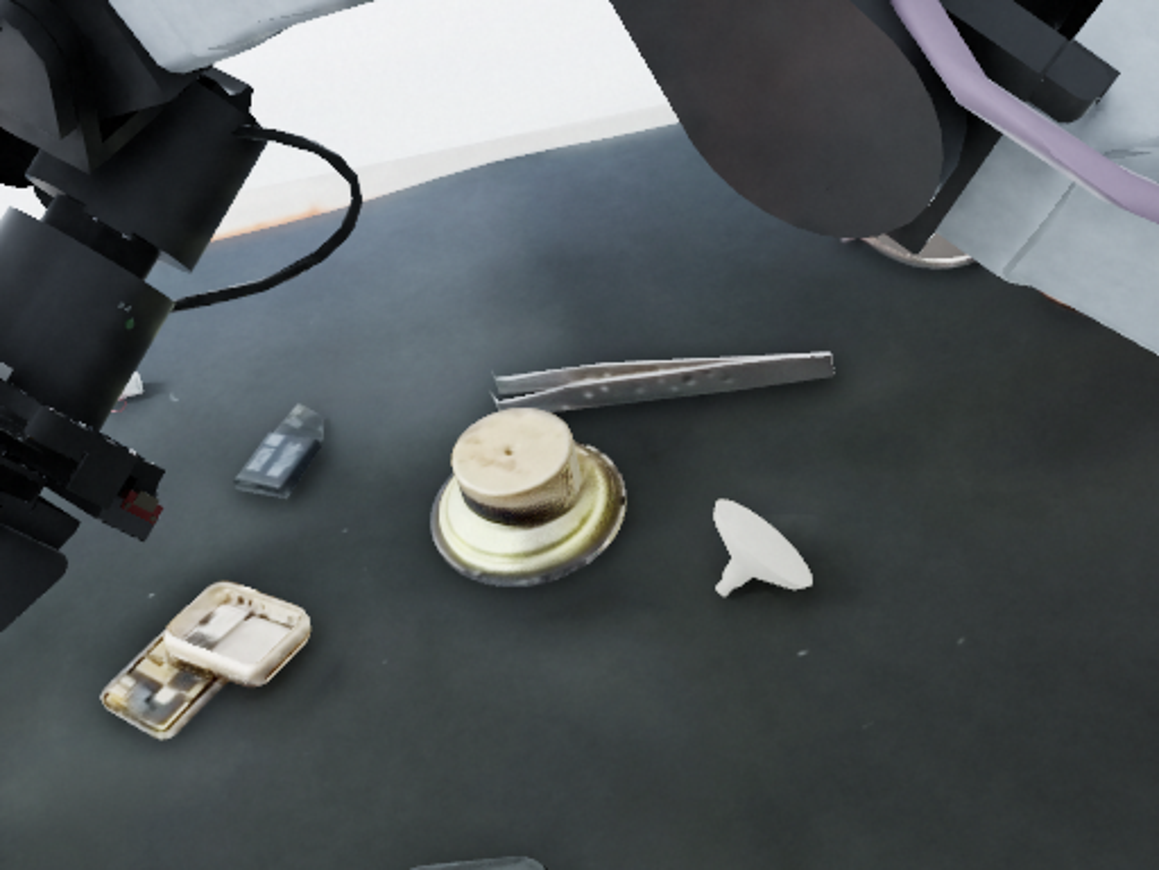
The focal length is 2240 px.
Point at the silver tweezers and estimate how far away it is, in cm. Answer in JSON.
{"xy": [675, 381], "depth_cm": 76.1}
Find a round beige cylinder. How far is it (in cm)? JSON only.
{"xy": [530, 515], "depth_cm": 71.2}
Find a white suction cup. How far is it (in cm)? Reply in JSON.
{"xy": [741, 526], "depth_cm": 68.7}
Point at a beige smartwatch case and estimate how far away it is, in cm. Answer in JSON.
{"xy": [236, 615], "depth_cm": 72.3}
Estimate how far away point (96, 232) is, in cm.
65.6
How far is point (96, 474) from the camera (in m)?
0.639
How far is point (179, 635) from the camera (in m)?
0.715
